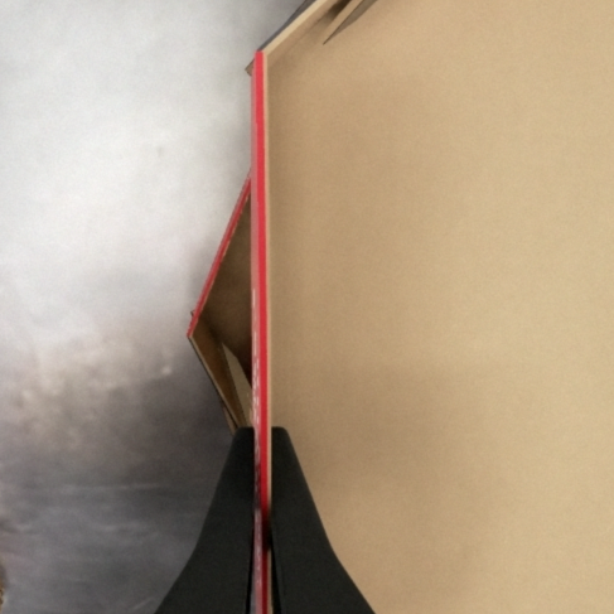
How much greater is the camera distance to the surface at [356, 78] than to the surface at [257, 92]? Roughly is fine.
0.04 meters
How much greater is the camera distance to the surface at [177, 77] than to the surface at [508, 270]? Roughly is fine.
0.07 meters
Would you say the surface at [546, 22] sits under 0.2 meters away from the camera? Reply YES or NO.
YES
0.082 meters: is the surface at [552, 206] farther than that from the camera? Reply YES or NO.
YES
